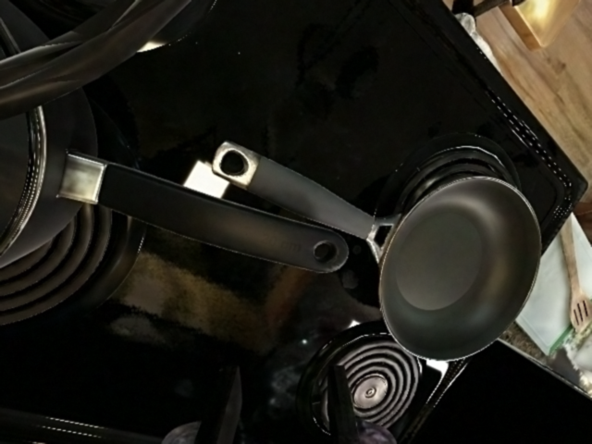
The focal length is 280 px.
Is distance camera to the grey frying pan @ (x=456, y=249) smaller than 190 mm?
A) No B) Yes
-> A
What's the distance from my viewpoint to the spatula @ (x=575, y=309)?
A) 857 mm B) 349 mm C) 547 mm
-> C
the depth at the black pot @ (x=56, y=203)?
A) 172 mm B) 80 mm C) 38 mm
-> A
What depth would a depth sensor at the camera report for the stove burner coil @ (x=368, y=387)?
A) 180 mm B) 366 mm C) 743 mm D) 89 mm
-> B
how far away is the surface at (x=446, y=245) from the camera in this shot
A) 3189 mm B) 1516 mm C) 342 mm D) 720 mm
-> C
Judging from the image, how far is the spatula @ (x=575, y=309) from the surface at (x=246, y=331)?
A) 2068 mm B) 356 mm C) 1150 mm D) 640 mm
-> D
